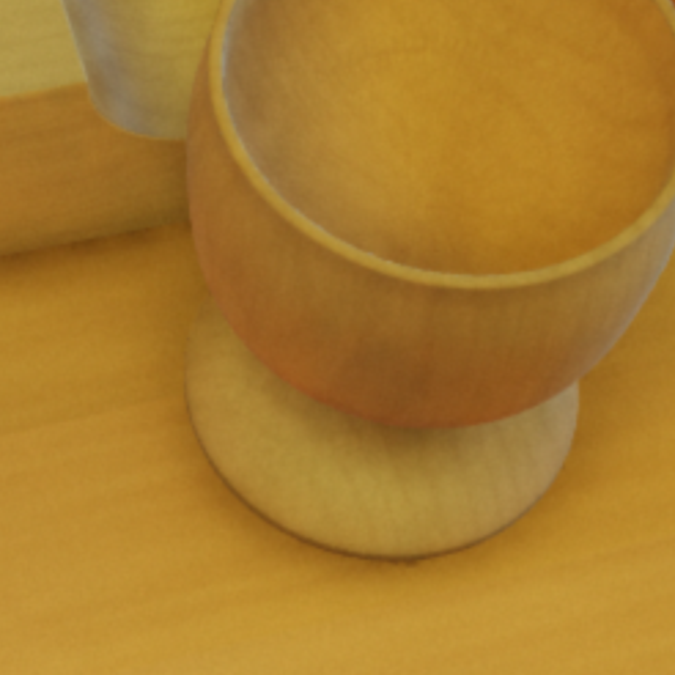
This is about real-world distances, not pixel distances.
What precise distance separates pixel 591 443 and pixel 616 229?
46 mm

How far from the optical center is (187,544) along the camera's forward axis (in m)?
0.345

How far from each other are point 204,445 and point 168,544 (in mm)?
11

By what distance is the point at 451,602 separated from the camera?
345 mm

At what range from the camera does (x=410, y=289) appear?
0.297 meters

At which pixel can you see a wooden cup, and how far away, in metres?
[418,144], 0.329 metres

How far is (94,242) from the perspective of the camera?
363mm

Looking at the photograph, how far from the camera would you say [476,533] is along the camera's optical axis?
0.345m

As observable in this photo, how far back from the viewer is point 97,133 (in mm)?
344

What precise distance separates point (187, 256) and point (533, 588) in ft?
0.172

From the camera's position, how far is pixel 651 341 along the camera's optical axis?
0.364 meters

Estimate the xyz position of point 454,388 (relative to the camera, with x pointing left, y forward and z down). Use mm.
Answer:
(-11, 310, 5)

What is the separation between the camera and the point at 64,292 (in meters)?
0.359

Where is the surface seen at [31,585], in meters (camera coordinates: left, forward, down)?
(0.031, 0.340, 0.025)
